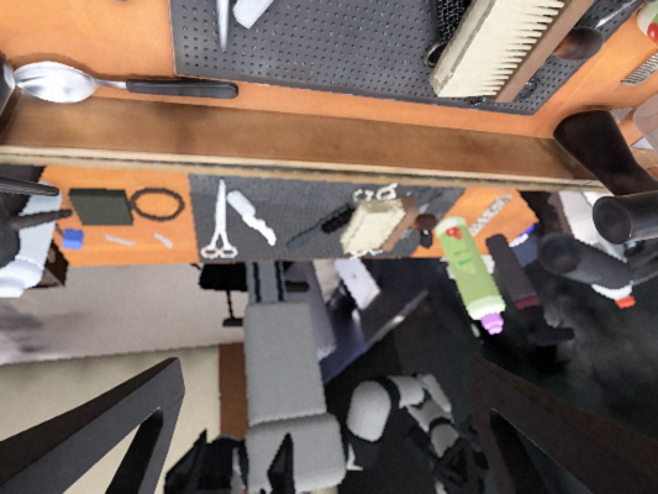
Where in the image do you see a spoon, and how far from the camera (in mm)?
[61,89], 304 mm

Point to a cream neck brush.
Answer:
[482,42]

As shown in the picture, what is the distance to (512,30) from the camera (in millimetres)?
285

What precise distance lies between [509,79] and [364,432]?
332 millimetres

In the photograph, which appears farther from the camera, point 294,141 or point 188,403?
point 294,141

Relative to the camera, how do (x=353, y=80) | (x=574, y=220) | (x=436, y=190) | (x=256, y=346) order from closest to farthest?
(x=256, y=346) → (x=353, y=80) → (x=436, y=190) → (x=574, y=220)

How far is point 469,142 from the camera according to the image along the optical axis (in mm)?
442

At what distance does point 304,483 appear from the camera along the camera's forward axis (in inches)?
8.83

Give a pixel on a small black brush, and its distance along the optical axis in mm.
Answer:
(448, 14), 290 mm

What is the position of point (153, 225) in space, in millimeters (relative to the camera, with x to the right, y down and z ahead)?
(-149, -18, 287)

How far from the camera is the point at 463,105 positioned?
0.411 meters

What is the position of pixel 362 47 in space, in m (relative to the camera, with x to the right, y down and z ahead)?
(0.030, -0.184, 0.323)

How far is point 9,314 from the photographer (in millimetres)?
226

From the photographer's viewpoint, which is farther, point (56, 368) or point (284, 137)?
point (284, 137)

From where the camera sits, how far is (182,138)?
1.066ft

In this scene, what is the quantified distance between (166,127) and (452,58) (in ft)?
0.881

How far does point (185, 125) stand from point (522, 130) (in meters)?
0.423

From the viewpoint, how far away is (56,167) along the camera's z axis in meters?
0.290

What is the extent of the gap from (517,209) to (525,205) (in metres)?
0.015

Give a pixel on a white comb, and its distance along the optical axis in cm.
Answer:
(641, 75), 41.9 cm

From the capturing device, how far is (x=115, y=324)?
0.241 meters
